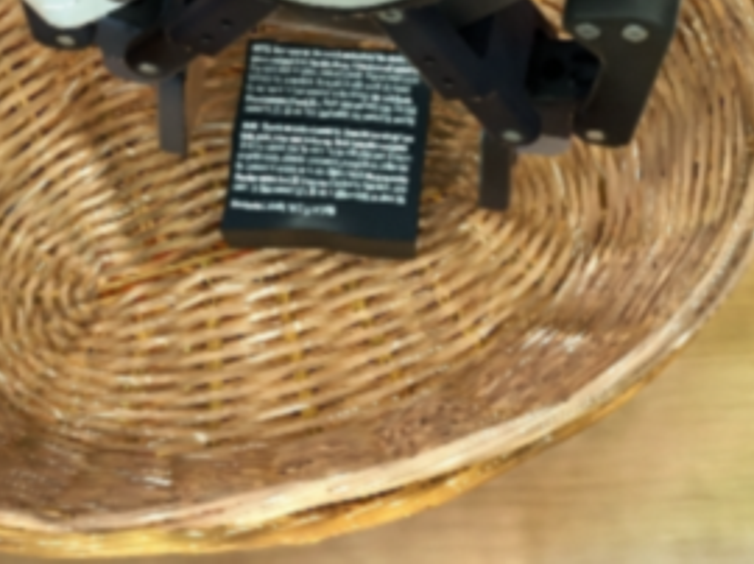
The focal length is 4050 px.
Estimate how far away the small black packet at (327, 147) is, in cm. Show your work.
Real size ~ 4.7 cm
Edge pixels: (317, 248), (337, 48)
Size in pixels = sqrt((337 - 317)**2 + (248 - 48)**2) = 201 px
Distance = focal length * real size / size in pixels = 4050 * 4.7 / 201 = 94.7 cm
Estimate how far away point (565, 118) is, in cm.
86.3
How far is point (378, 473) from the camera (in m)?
0.840
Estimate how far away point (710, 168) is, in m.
0.890
